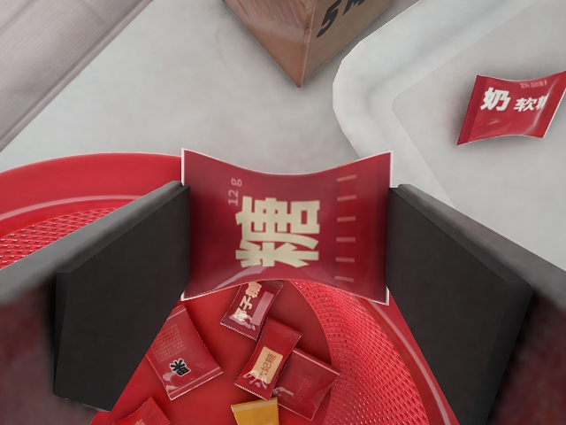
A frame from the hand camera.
**What's the camera depth reading for pixel column 505, row 232, in cm?**
14.2

**Would pixel column 291, row 243 be farther from the viewpoint than the plain dark red candy packet seen at column 299, row 392?**
No.

**Estimate the camera's range to pixel column 305, row 217. Give it in cm.**
7.6

**camera to pixel column 127, row 134 distance pls
Give it in cm.**
24.2

**Give the depth of pixel column 446, row 149 relative to the camera. Give it in cm.**
14.0

**Quick one: depth of pixel column 117, row 76, in cm?**
24.0

